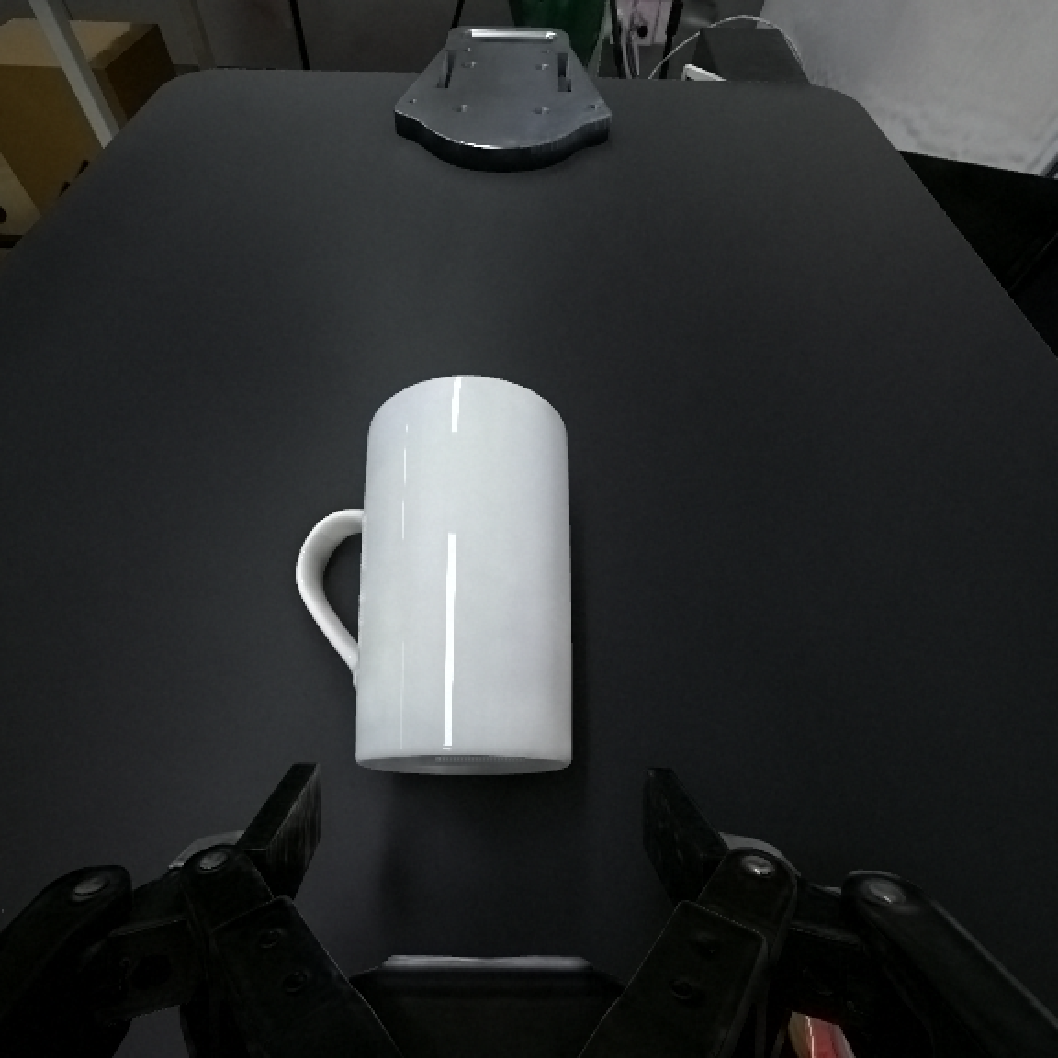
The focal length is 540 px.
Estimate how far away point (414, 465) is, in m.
0.186
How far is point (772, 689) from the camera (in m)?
0.221
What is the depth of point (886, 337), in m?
0.340
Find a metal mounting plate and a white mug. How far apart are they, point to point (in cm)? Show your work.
Metal mounting plate: at (517, 72), depth ≈ 52.1 cm
White mug: at (436, 458), depth ≈ 18.4 cm
Offset across the image ≈ 41.7 cm
Depth offset = 52.1 - 18.4 = 33.7 cm
Total distance = √(offset across the image² + depth offset²) = √(41.7² + 33.7²) = 53.6 cm
